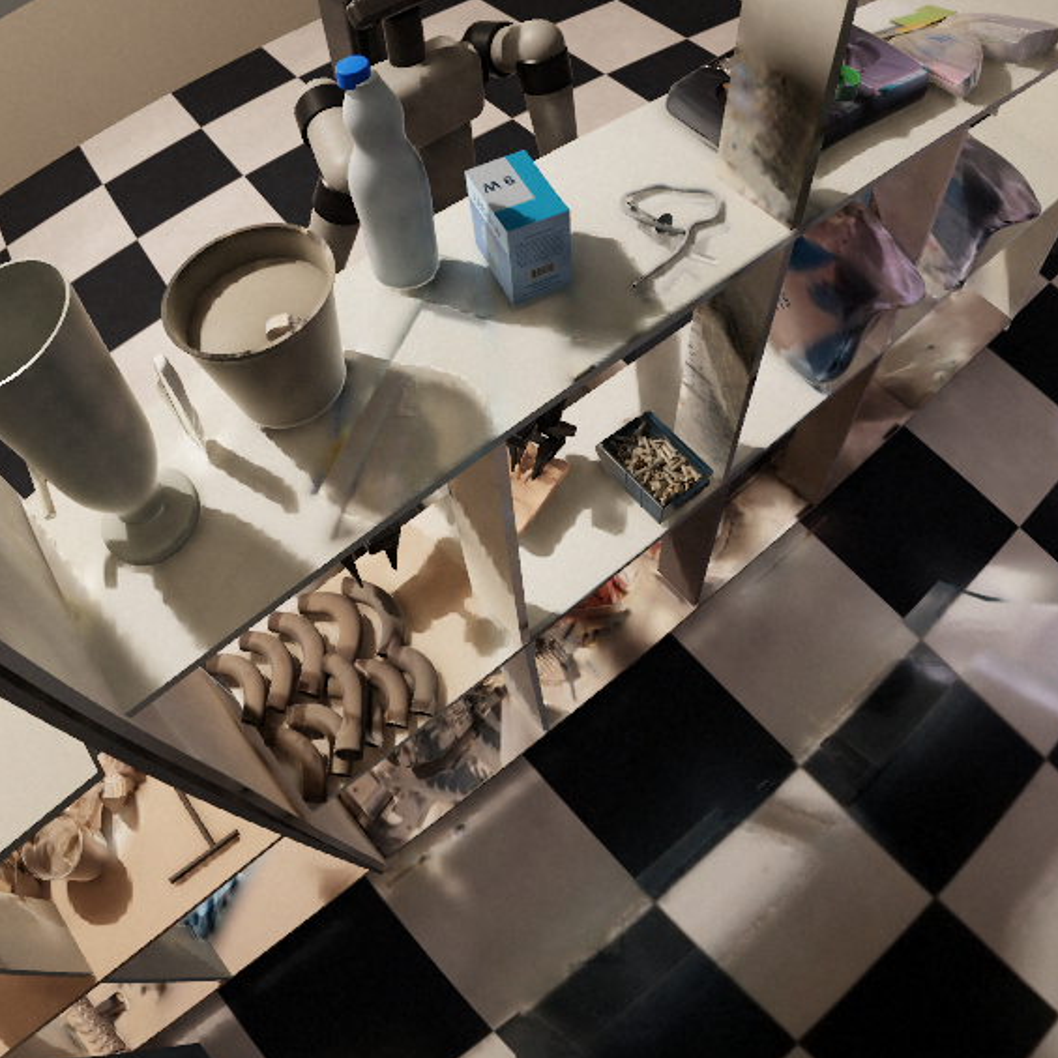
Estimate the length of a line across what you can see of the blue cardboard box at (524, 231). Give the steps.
True size ~ 15.0 cm
Edges: (497, 159), (548, 293)
Size in the image = sqrt((548 - 497)**2 + (293 - 159)**2) = 143 px
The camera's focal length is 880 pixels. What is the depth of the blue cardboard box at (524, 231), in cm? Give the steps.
Distance = focal length * true size / size in the image = 880 * 15.0 / 143 = 92.3 cm
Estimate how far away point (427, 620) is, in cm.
130.2
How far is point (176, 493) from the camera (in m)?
0.749
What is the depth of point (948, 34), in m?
1.147
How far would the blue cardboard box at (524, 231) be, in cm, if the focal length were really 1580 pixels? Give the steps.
Distance = focal length * true size / size in the image = 1580 * 15.0 / 143 = 165.7 cm
